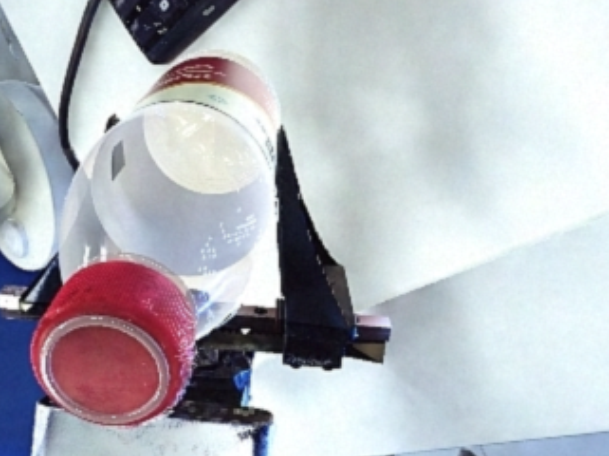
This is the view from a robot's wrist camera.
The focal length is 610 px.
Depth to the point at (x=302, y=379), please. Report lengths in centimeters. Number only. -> 51.5
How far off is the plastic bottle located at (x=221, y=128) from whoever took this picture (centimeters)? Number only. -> 17.8
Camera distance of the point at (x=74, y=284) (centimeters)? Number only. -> 11.7
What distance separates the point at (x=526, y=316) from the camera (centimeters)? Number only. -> 38.4
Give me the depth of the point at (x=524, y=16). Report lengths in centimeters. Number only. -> 28.7
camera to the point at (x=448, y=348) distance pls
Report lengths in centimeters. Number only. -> 42.2
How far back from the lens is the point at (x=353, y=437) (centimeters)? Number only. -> 49.8
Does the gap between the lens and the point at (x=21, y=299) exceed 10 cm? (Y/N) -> Y.
